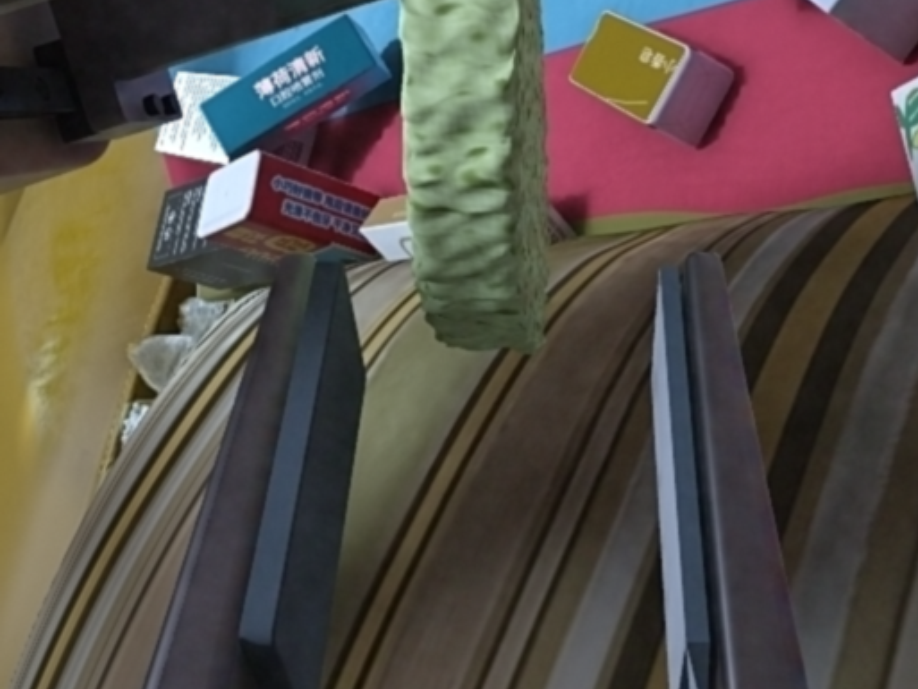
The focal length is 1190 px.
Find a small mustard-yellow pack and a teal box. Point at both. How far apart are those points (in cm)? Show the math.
Small mustard-yellow pack: at (684, 113), depth ≈ 34.5 cm
Teal box: at (348, 76), depth ≈ 47.3 cm
Gap across the image ≈ 12.3 cm
Depth gap = 47.3 − 34.5 = 12.8 cm
Total distance = √(gap across the image² + depth gap²) = √(12.3² + 12.8²) = 17.8 cm
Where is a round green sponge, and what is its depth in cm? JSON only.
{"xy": [503, 167], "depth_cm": 12.0}
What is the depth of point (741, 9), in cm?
35.8
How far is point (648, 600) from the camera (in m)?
0.22
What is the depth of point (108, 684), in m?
0.33
